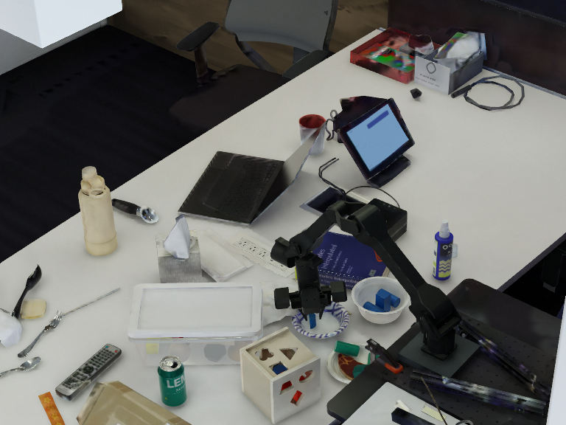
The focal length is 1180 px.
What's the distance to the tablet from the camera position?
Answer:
3.62 m.
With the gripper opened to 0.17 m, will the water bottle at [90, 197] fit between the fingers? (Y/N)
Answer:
Y.
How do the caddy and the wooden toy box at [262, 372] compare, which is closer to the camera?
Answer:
The wooden toy box.
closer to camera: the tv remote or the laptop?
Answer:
The tv remote.
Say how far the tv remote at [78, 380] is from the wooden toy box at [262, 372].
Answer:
0.49 m.
